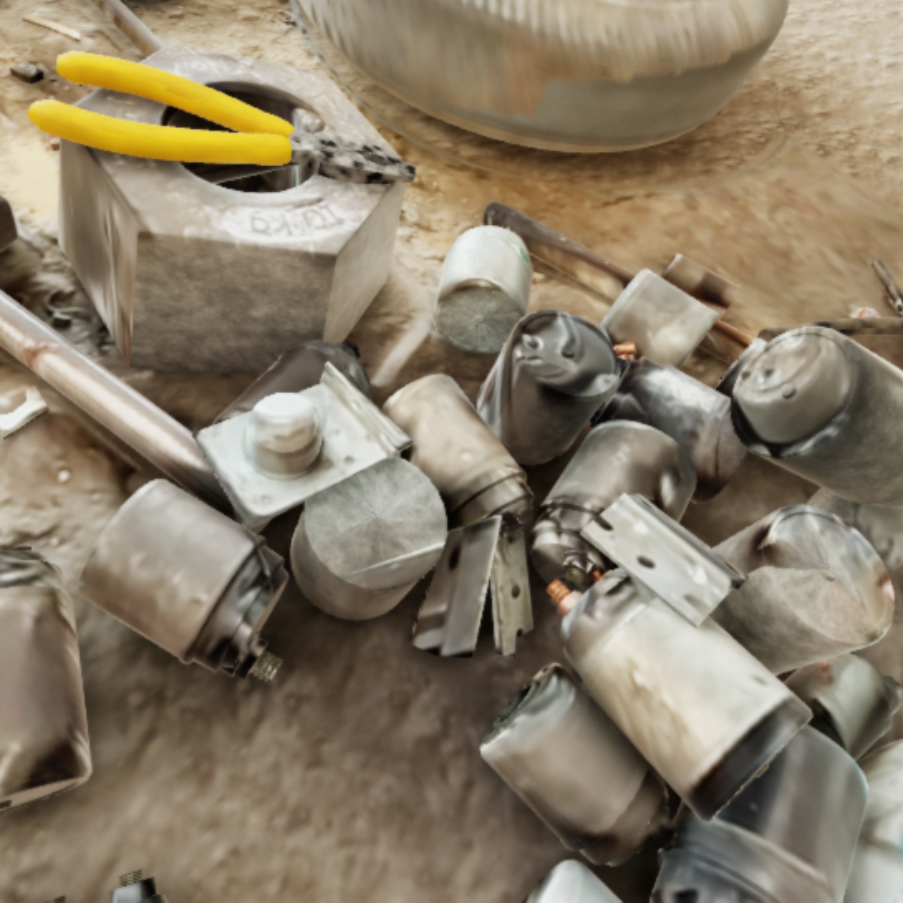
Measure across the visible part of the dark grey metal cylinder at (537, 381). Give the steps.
True size ≈ 5.5 cm
Opposite edges: (500, 353), (589, 419)
Size in the image = √((589 − 500)² + (419 − 353)²) = 111 px
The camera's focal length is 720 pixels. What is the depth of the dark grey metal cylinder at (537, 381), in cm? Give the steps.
Depth = focal length × true size ÷ size in the image = 720 × 5.5 ÷ 111 = 35.7 cm
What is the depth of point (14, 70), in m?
0.48
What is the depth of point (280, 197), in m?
0.35
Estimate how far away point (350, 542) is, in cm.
29.3
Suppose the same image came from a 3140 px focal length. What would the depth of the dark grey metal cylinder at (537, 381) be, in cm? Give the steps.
Depth = focal length × true size ÷ size in the image = 3140 × 5.5 ÷ 111 = 155.6 cm
